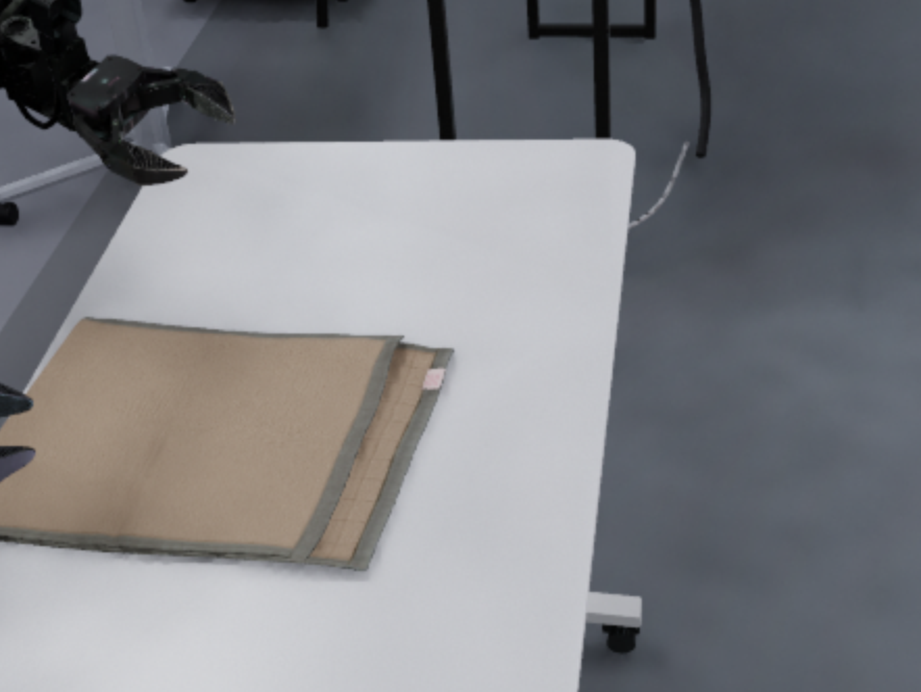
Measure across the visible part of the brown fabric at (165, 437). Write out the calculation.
Actual size ~ 41.3 cm
Opposite edges: (2, 426), (412, 455)
Apparent size = sqrt((412 - 2)**2 + (455 - 426)**2) = 411 px
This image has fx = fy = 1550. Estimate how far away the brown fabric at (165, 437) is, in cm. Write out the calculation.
Distance = focal length * actual size / apparent size = 1550 * 41.3 / 411 = 155.8 cm
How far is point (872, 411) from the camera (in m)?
2.693
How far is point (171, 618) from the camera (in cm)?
131.7
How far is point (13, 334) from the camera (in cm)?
310.6
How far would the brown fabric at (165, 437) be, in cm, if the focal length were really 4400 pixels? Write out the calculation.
Distance = focal length * actual size / apparent size = 4400 * 41.3 / 411 = 442.1 cm
